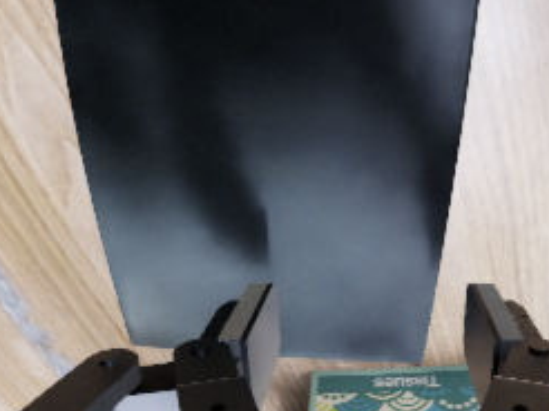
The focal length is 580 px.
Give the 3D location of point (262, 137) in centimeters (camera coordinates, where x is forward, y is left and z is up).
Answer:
(16.2, 0.4, 1.9)

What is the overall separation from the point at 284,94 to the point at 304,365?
21.6cm

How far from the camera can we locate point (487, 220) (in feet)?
0.856

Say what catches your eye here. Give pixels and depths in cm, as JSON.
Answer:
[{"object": "black lid", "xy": [237, 81], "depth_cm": 15.4}]

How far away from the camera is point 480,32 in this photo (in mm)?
215

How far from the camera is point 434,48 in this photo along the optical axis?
141 mm

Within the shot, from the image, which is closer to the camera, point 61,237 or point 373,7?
point 373,7

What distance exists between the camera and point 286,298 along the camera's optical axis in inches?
7.60

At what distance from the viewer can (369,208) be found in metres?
0.170

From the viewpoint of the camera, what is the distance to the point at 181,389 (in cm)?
9.1

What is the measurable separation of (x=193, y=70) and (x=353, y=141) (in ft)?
0.158

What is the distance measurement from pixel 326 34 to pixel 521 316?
86 millimetres

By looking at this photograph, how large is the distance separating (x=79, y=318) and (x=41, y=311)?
1.04 inches

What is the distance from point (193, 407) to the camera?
0.282ft

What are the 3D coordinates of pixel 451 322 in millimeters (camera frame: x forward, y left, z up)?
(299, -96, -63)

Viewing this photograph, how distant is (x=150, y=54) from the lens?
0.501 ft

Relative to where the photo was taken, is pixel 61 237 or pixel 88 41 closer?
pixel 88 41
